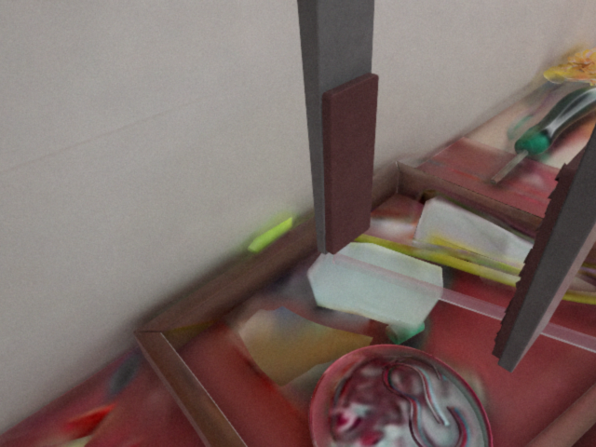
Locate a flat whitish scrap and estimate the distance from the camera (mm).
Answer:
(348, 292), 238 mm

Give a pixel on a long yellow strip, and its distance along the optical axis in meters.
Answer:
[440, 257], 0.259 meters

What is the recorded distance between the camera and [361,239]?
28.2 centimetres

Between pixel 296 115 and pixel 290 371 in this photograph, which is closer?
pixel 290 371

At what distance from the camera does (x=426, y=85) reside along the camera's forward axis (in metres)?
0.315

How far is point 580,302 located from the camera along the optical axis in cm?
22.5

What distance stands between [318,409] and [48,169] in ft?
0.505

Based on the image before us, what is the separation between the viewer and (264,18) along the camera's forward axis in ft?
0.647

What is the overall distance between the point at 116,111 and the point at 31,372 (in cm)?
13.0

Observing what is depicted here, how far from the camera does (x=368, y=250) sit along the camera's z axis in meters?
0.272

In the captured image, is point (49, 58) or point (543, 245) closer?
point (543, 245)

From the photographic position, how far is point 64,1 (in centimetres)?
14.1

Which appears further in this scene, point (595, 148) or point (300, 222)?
point (300, 222)

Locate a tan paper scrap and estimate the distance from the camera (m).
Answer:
[273,342], 0.225 m

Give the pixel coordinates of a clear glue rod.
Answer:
(442, 294)

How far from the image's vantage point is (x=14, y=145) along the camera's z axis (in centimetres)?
14.9

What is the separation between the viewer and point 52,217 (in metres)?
0.169

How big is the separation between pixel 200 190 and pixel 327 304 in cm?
9.3

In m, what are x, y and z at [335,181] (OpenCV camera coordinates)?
(0.011, -0.012, 0.120)

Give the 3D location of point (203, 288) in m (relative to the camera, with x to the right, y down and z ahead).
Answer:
(-0.053, 0.037, 0.233)

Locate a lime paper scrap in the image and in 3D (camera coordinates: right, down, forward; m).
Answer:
[272, 235], at (-0.016, 0.007, 0.261)

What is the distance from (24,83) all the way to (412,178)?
0.245 meters
